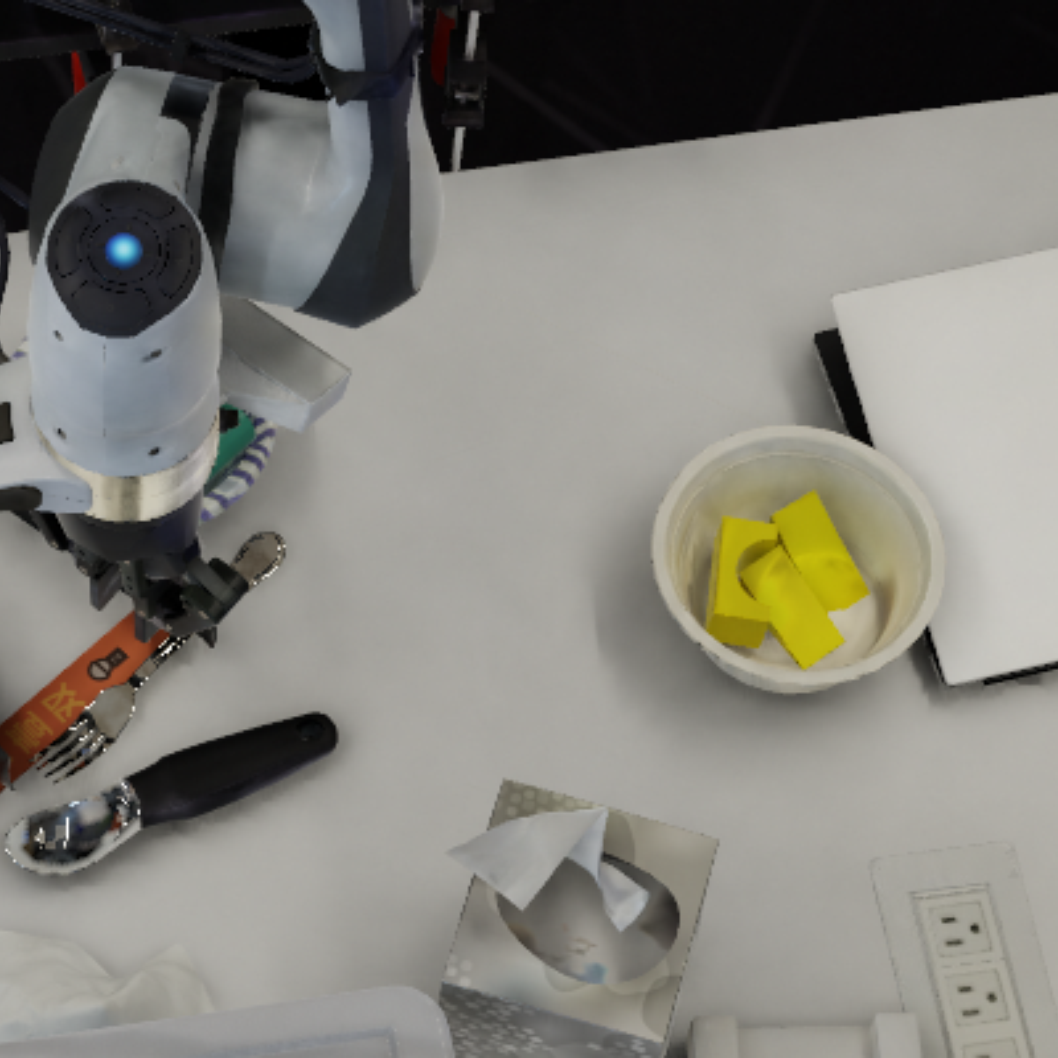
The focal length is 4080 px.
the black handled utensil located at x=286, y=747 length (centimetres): 18
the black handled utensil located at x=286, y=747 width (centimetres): 3
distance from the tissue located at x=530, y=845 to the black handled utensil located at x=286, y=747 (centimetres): 21
